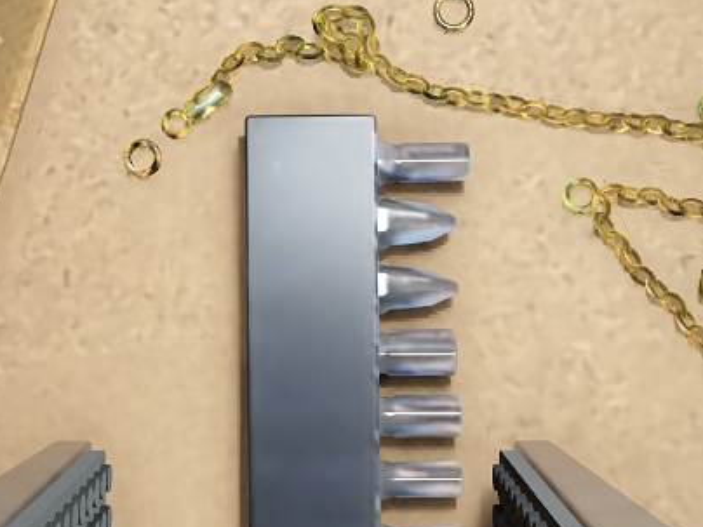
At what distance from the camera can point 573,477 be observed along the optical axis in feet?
0.410

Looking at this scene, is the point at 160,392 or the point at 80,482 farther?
the point at 160,392

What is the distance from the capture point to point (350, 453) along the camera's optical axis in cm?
15.3

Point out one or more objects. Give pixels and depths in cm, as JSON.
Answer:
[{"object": "gold chain", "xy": [199, 103], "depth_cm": 15.8}, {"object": "small ring clasp", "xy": [463, 25], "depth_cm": 16.0}, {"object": "plain black bit strip", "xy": [291, 517], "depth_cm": 15.3}]

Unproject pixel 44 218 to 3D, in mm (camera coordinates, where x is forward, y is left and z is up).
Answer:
(162, 42, 6)

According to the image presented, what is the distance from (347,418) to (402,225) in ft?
0.084

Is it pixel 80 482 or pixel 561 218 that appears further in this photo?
pixel 561 218

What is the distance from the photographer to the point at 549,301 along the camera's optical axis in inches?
6.42

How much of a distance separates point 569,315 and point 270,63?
0.053 metres

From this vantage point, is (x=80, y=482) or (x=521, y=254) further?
(x=521, y=254)

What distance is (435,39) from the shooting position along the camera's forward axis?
0.162 meters

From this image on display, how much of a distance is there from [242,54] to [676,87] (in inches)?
2.32

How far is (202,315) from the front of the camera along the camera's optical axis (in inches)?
6.40

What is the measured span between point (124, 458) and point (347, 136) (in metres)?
0.054

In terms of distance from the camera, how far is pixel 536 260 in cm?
16.3

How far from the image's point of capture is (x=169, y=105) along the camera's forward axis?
0.162 metres

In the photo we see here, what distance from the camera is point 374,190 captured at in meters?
0.152

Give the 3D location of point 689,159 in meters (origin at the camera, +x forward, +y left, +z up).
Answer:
(0.163, -0.046, 0.014)
